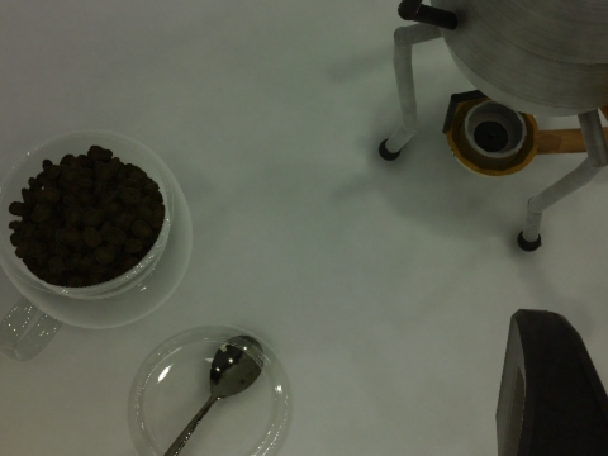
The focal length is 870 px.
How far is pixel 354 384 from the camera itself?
480 mm

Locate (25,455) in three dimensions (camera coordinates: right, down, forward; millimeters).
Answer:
(-148, 121, 467)

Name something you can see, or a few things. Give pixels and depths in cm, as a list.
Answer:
- silver metal pot (601, 50): 32.1 cm
- clear coffee cup (91, 309): 42.7 cm

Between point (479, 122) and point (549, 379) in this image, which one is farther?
point (479, 122)

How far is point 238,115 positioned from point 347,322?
147mm

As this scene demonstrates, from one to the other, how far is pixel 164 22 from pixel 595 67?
31.9 centimetres

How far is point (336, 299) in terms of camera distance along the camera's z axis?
0.498 meters

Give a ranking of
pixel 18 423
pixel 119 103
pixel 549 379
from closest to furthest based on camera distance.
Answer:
pixel 549 379 < pixel 18 423 < pixel 119 103

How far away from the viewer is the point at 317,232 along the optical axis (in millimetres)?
512

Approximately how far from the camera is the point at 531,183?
523 mm

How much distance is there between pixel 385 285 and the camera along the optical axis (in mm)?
500

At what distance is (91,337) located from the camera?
1.607 feet

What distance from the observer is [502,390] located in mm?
122

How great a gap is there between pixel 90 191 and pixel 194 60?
14.2cm

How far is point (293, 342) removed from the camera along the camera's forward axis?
48.9 centimetres

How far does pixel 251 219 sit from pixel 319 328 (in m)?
0.077

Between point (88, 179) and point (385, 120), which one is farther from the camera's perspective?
point (385, 120)

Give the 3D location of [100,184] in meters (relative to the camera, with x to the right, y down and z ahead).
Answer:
(-0.103, -0.022, 0.442)
